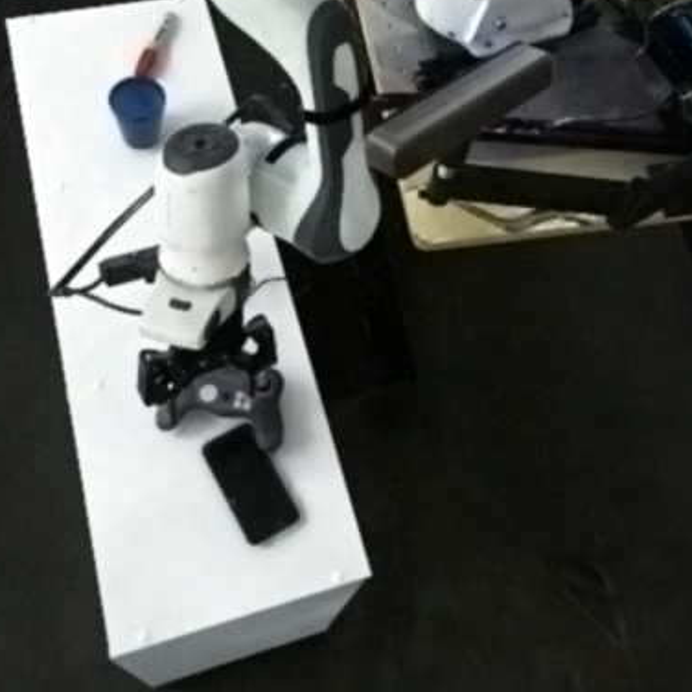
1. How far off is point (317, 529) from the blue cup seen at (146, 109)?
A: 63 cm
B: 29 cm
A
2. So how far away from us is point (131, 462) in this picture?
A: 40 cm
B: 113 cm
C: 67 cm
B
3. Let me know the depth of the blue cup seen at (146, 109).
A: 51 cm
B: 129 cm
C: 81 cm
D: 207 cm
B
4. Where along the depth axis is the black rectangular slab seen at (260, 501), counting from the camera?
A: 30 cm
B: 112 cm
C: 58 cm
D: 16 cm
B
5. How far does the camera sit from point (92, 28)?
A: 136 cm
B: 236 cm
A
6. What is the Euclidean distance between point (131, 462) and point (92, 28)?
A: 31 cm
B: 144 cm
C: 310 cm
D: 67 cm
D
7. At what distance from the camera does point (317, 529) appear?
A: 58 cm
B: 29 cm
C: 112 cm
C
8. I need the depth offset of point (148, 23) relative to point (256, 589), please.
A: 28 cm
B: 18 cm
A
